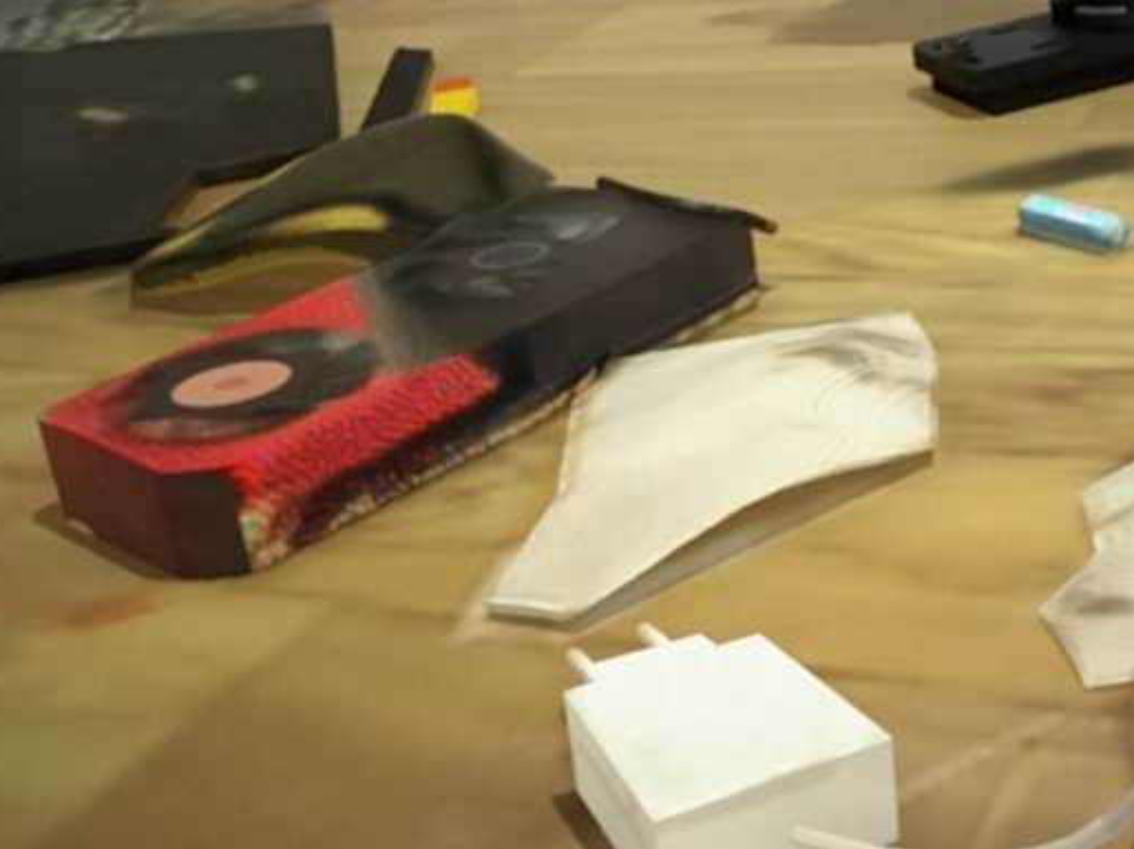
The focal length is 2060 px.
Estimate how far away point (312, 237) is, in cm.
78.2
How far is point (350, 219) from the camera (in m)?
0.776
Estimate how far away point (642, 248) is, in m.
0.711
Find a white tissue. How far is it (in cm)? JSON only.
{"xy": [635, 425], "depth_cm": 62.0}
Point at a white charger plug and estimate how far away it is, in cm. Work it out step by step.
Position in the image: (664, 763)
Edges: (585, 800), (848, 703)
Size in pixels = √((848 − 585)² + (800 − 703)²) = 280 px
Real size ≈ 6.3 cm
Distance from the camera = focal length × real size / size in pixels = 2060 × 6.3 / 280 = 46.4 cm
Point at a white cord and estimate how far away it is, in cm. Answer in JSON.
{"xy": [823, 845], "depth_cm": 41.5}
